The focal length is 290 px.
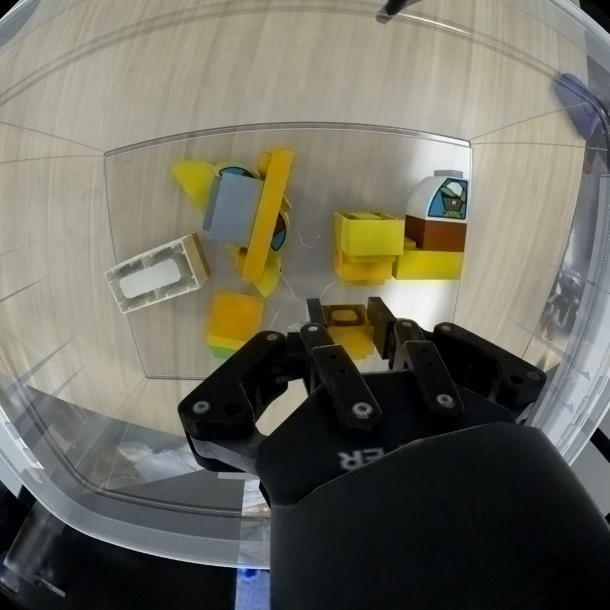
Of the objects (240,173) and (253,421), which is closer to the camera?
(253,421)

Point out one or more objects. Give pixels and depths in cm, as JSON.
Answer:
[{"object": "yellow toy block", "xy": [380, 236], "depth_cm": 14.5}]

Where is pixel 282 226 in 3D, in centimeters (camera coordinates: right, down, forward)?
(-1.3, -4.4, 15.6)

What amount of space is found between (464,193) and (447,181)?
15mm

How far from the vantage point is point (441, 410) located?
0.232ft

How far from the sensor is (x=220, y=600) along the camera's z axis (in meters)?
0.133

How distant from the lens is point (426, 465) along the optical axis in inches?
1.40

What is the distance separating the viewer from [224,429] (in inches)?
2.98

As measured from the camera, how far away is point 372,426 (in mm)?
68

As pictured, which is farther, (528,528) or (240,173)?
(240,173)

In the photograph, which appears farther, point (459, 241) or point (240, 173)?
point (459, 241)

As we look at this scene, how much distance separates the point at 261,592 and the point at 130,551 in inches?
15.89

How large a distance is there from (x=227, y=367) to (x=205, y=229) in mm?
67

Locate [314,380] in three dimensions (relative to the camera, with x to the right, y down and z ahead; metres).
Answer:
(0.004, 0.028, 0.103)

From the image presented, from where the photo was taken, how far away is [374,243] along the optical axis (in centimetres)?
14.7

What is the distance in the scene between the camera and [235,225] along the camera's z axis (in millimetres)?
124

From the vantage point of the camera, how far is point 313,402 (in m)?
0.085

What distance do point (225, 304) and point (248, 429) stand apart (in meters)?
0.113
